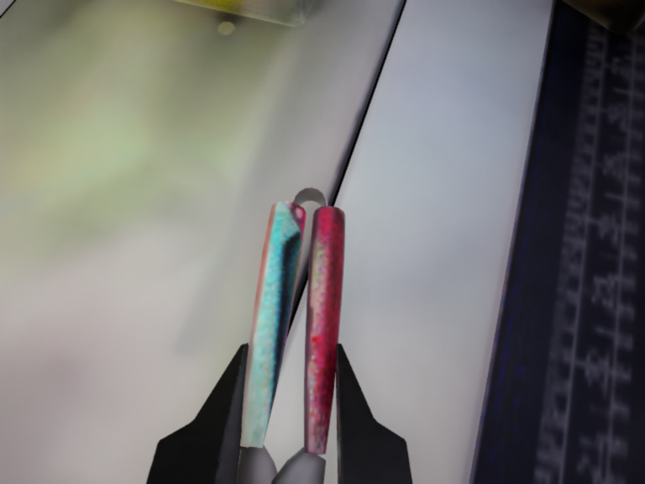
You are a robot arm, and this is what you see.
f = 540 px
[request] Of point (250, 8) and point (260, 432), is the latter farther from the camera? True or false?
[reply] false
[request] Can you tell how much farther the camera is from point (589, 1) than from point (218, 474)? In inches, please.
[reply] Something like 5.0 inches.
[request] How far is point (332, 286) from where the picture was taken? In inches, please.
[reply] 5.4 inches or so.
